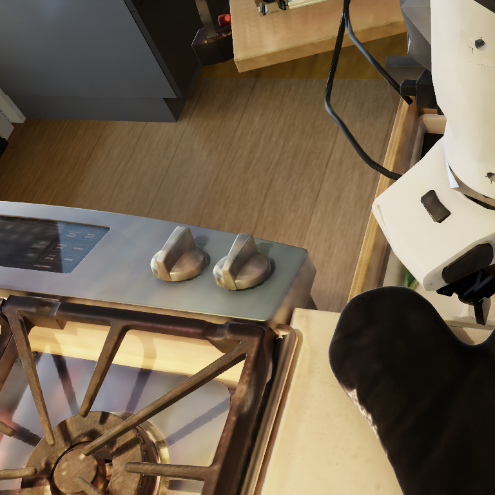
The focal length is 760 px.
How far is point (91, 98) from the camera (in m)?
2.230
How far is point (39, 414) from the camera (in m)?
0.657
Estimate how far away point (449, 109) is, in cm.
36.2
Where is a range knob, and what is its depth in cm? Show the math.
Location: (242, 254)
Edge pixels: (228, 254), (262, 280)
Apparent size = √((262 − 228)² + (280 − 254)²) = 43 px
Physical size ≈ 4.0 cm
Depth = focal length × physical size ÷ apparent size = 760 × 4.0 ÷ 43 = 70.7 cm
